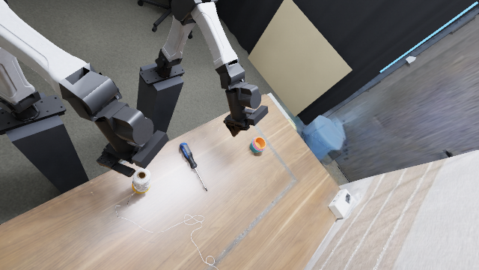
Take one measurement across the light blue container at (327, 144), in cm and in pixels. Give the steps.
True size: about 42.7 cm
Endpoints: (311, 122), (337, 157)
Apparent size = sqrt((337 - 311)^2 + (157 - 122)^2) = 44 px
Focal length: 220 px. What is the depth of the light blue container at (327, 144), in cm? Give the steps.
Depth = focal length * true size / apparent size = 220 * 42.7 / 44 = 213.5 cm
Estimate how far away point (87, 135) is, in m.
1.582
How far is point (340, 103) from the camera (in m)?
2.222
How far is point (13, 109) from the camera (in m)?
0.623
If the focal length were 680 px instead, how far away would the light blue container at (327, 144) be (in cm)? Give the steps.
Depth = focal length * true size / apparent size = 680 * 42.7 / 44 = 659.9 cm
